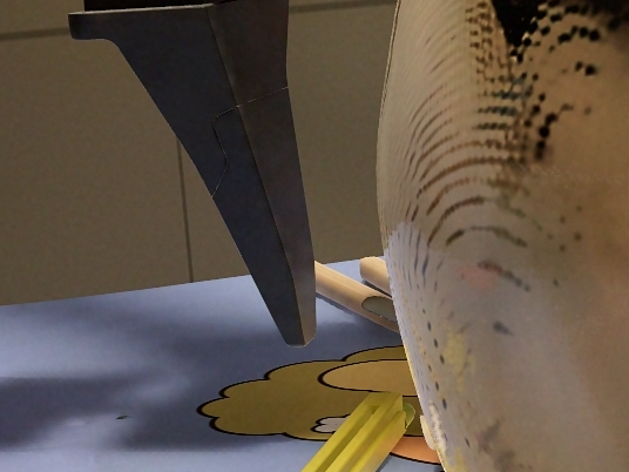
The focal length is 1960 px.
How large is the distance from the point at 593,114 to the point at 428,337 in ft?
0.115

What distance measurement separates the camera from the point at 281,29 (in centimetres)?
40.3

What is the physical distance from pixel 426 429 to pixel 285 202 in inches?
2.74

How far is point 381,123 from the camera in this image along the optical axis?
0.214 meters

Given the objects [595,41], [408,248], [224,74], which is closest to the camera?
[595,41]

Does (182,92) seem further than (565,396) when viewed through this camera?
Yes

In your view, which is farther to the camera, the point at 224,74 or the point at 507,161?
the point at 224,74

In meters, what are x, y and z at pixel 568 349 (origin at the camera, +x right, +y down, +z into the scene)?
(0.024, 0.011, 0.187)

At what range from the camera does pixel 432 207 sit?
198mm

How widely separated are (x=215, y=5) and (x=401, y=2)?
15.6cm

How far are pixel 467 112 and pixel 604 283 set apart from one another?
23 millimetres

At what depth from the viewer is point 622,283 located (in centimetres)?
18.1

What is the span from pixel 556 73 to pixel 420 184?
0.022 metres

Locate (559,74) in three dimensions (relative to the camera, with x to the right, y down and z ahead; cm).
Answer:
(2.3, -1.5, 18.4)

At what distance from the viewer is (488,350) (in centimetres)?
19.5

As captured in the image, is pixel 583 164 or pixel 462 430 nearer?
pixel 583 164

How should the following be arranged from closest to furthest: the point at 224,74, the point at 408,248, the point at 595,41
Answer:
1. the point at 595,41
2. the point at 408,248
3. the point at 224,74

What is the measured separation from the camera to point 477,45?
0.192m

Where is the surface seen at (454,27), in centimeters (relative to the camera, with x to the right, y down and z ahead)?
(1.4, -2.1, 19.5)

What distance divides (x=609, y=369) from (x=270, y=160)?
202 mm

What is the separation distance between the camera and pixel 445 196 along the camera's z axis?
19.6 cm

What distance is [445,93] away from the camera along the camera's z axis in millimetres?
196

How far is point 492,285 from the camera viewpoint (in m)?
0.192
